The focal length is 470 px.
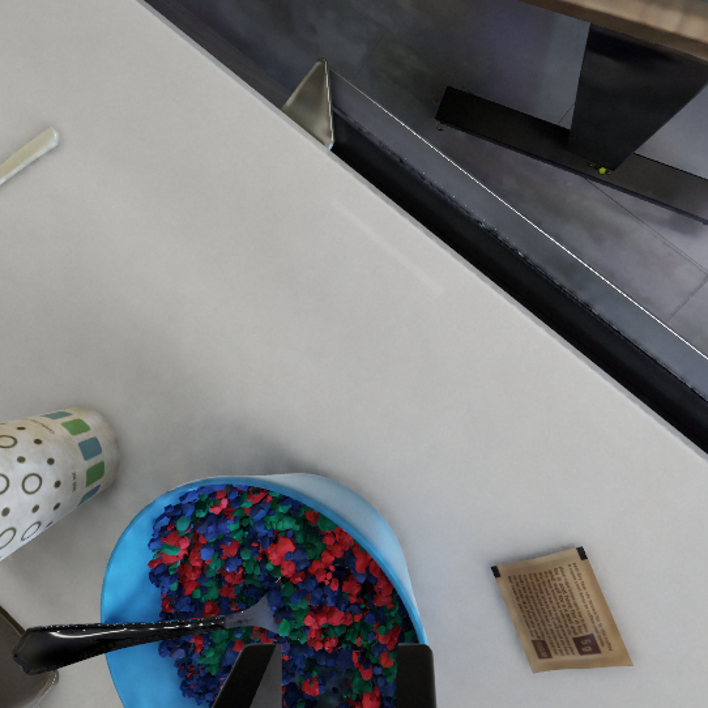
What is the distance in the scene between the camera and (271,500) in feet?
0.859

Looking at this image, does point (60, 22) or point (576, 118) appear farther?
point (576, 118)

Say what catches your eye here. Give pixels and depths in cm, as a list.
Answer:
- metal spoon (103, 638): 27.4 cm
- brown packet (568, 617): 24.8 cm

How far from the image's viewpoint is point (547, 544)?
0.824 ft

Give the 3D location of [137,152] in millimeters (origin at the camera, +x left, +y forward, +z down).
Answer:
(132, 294, -126)

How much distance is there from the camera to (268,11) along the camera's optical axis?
3.654 ft

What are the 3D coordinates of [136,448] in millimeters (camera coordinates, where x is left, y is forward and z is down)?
(141, 337, 60)

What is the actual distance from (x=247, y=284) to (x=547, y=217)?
0.897 m

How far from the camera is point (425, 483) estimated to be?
270mm

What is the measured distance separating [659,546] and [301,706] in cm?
20.6

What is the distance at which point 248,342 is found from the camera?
0.959ft

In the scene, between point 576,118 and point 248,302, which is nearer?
point 248,302

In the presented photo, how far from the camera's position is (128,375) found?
32.8 centimetres

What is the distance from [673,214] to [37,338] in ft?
3.546

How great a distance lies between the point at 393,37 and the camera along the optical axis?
1019 millimetres

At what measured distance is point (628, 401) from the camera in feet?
0.729

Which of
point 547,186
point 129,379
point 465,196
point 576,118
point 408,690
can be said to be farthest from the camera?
point 547,186

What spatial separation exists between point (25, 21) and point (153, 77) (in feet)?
0.342
